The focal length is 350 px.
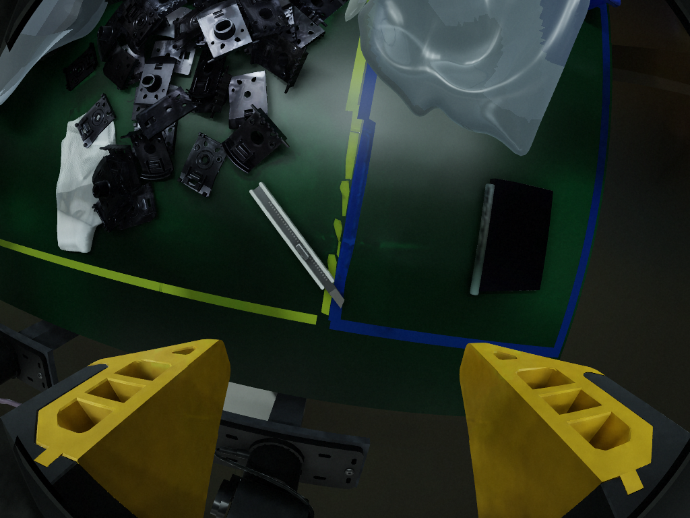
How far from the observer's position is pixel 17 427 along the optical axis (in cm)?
3.6

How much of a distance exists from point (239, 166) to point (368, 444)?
0.330 metres

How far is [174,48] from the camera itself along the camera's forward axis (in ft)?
0.878

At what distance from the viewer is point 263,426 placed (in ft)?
1.174

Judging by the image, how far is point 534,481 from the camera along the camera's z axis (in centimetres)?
4.9

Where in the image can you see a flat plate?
[118,52]

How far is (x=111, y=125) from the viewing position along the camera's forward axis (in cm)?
29.9

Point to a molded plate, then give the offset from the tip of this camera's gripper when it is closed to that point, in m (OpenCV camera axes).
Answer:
(160, 110), offset (-0.169, -0.165, 0.170)

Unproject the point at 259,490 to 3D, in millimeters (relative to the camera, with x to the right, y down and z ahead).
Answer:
(-76, 204, 251)

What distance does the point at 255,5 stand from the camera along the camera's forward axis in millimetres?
243

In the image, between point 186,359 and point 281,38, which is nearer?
point 186,359

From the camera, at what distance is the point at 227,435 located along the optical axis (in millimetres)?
354

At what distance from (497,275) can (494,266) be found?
0.033 feet

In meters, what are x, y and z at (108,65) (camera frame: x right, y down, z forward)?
(-0.261, -0.214, 0.276)

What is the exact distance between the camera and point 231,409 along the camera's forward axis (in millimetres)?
663

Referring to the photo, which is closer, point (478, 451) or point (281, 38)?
point (478, 451)

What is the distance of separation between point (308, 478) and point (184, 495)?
36.4 cm

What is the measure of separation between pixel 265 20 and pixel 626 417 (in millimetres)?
341

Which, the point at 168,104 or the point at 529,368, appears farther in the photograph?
the point at 168,104
